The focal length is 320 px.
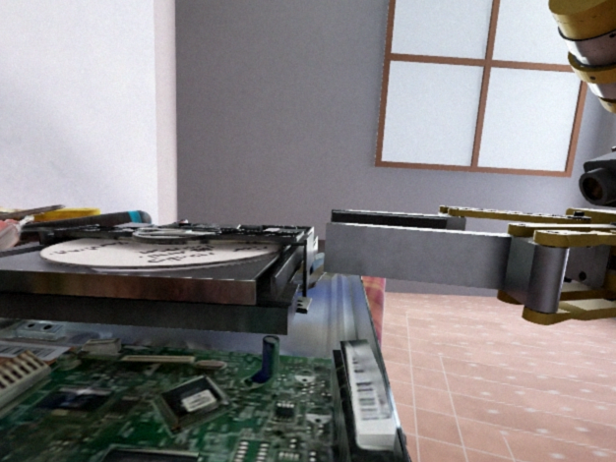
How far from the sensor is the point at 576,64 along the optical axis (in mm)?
311

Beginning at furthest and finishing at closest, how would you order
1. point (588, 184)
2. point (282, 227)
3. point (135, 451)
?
point (282, 227), point (588, 184), point (135, 451)

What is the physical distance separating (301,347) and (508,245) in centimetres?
10.0

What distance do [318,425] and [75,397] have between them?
78mm

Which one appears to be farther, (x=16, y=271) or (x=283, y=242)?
(x=283, y=242)

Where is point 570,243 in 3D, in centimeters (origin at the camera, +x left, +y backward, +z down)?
(-8.6, -10.4, 0.4)

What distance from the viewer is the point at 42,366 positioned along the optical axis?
0.11m

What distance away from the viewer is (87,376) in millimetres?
113

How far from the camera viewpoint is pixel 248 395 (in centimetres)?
10.6

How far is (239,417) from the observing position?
0.315 feet

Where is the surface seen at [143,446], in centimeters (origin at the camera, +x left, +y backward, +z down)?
(4.4, -8.4, 5.7)

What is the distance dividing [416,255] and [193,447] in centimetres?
10.0

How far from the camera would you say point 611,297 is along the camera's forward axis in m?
0.14

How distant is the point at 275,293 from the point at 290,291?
12mm

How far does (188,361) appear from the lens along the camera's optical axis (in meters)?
0.12

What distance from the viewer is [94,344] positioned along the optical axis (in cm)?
12.4
